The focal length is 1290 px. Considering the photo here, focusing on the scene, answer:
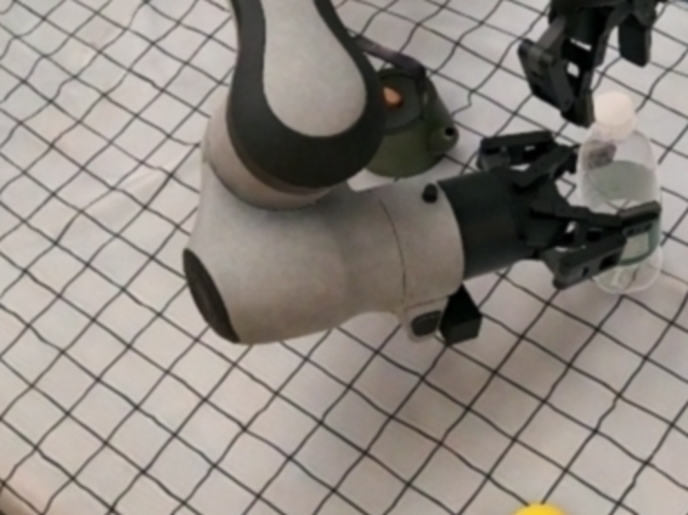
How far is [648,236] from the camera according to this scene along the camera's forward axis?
98.5 cm

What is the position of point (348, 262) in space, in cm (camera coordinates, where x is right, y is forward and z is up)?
(0.3, 85.8, -0.3)

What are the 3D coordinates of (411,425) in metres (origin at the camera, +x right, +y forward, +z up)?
(0.054, 1.041, -0.134)

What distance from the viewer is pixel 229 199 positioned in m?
0.872

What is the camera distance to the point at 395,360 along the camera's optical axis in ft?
3.529

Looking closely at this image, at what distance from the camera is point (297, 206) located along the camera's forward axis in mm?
875

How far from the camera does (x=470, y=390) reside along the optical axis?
3.430ft

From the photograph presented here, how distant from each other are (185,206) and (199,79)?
0.156m

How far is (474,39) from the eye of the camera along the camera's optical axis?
1229 mm

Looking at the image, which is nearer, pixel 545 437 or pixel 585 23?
pixel 585 23

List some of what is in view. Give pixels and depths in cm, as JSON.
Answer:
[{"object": "dark green kettle", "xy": [397, 159], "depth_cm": 115.3}, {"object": "clear plastic bottle", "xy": [601, 185], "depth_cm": 93.1}]

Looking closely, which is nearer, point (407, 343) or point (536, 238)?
point (536, 238)

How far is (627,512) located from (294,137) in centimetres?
40.4

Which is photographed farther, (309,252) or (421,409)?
(421,409)

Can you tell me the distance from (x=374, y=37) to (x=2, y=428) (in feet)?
1.651

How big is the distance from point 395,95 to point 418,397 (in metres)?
0.275

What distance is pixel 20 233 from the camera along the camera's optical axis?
4.052ft

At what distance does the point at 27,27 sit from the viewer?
1.391m
